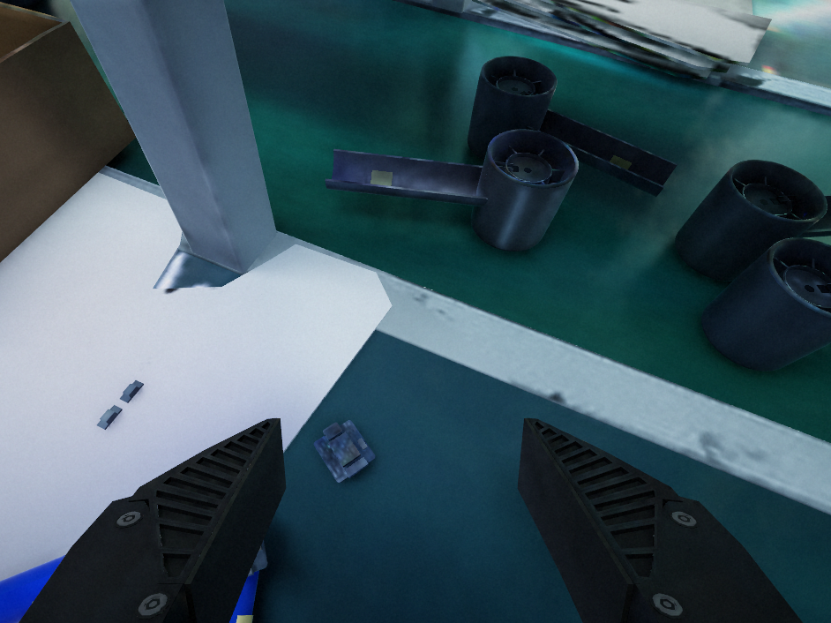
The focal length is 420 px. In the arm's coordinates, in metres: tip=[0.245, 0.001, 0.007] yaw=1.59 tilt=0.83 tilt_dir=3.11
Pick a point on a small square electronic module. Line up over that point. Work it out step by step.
Small square electronic module: at (340, 440)
Where the gripper would land: (390, 483)
Gap right in the image ~ -0.028 m
Gap up in the image ~ 0.021 m
Image right, in the arm's axes = (cos(yaw), sin(yaw)) = (cos(1.59), sin(1.59)) = (-0.019, 1.000)
Image up, in the arm's axes = (-sin(yaw), cos(yaw)) = (-1.000, -0.019)
Move = gap right * image right + gap up * image up = -0.028 * (-0.019, 1.000) + 0.021 * (-1.000, -0.019) = (-0.020, -0.028) m
Goal = tip + move = (0.245, 0.001) + (-0.020, -0.028) = (0.225, -0.027) m
Length of the move = sqrt((-0.020)**2 + (-0.028)**2) = 0.034 m
Lined up already (within 0.02 m)? 0.034 >= 0.02, so no
